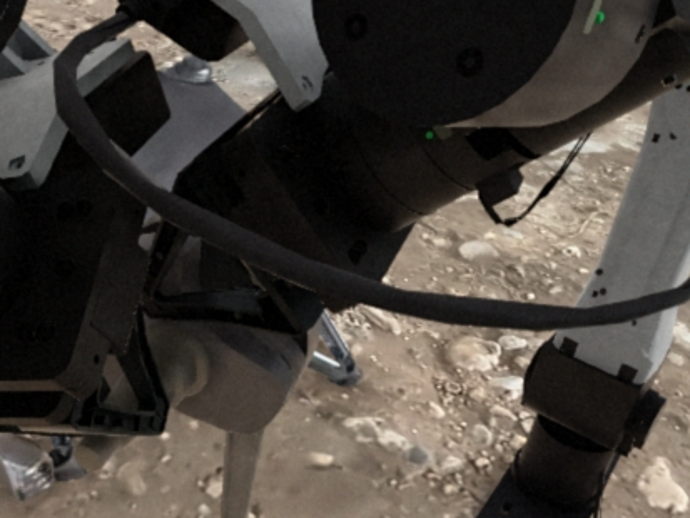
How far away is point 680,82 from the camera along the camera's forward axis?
0.238 metres

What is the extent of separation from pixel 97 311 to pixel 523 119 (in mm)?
111

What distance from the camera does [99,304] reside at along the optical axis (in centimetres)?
20.7

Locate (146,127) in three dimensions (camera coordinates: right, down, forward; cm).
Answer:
(-6.6, -4.2, 27.3)

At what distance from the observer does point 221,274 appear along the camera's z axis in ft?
1.137

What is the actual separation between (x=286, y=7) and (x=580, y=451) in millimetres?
428

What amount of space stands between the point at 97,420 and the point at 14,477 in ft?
1.123

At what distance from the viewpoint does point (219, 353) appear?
1.064 feet

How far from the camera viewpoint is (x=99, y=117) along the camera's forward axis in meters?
0.254

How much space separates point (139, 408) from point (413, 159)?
0.431 feet

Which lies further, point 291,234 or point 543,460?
point 543,460

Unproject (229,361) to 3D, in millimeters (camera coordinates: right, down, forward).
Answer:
(-47, 42, 325)

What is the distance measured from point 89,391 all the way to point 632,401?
1.363 feet

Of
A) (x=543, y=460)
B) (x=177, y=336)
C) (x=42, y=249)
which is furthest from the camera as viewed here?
(x=543, y=460)

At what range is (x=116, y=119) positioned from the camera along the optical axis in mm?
258

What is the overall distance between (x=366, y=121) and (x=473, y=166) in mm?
35

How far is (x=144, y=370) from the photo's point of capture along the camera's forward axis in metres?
0.281

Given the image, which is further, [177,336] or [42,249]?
[177,336]

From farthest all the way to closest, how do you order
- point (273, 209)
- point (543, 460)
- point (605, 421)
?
point (543, 460) → point (605, 421) → point (273, 209)

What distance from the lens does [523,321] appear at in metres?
0.164

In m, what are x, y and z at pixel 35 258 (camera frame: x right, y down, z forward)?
(-0.084, 0.000, 0.218)

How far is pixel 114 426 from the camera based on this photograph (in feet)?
0.888
